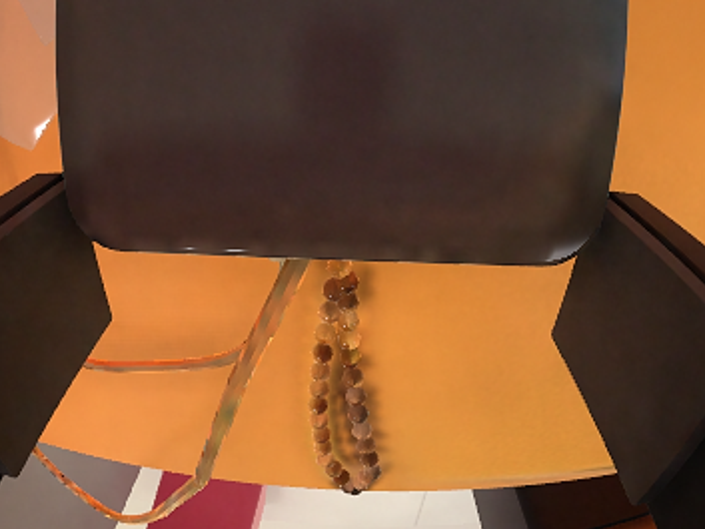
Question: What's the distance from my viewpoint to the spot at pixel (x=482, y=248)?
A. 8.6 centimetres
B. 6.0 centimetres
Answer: B

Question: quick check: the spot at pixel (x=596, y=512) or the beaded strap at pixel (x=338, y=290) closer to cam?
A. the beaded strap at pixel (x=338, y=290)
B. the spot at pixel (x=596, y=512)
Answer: A

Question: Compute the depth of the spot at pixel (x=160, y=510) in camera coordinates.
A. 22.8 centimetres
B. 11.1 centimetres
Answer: B

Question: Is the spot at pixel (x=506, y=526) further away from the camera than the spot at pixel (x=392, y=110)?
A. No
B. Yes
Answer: B

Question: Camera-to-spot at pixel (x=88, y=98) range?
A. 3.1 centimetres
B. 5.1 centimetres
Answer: B

